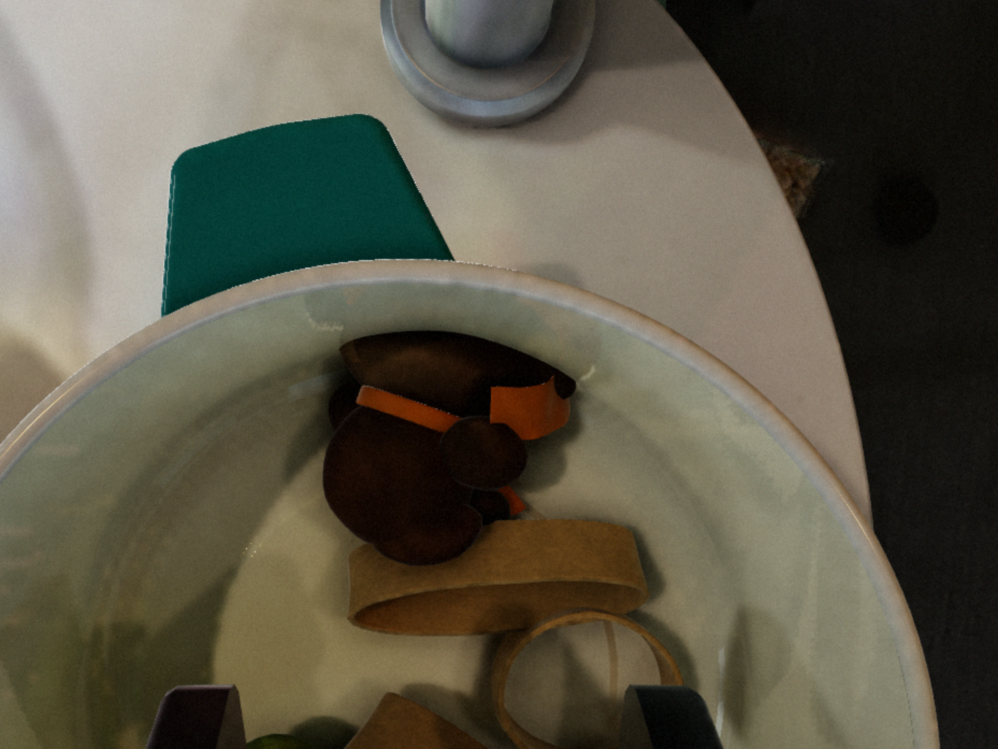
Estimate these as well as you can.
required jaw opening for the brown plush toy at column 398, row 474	1.3 inches.
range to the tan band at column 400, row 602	6.2 inches.
